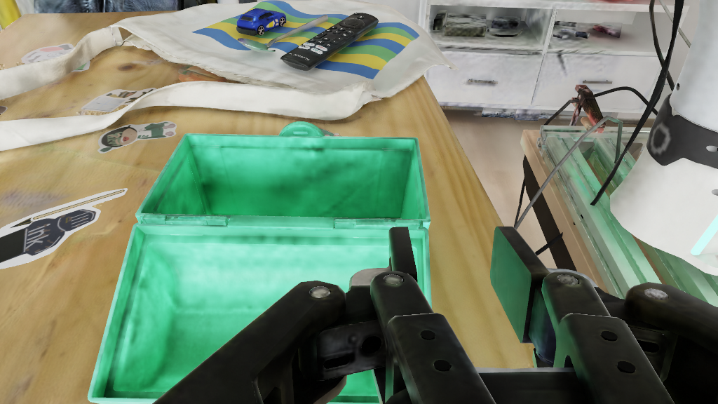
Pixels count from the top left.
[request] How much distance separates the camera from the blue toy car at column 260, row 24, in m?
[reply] 0.562 m
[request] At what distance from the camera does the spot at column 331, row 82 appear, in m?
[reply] 0.469 m
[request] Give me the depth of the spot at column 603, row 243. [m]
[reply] 0.559 m
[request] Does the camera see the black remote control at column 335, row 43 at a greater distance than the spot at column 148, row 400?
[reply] yes
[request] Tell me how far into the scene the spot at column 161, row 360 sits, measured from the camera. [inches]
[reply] 8.7 in
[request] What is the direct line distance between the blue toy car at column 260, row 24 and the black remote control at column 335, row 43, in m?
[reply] 0.109 m
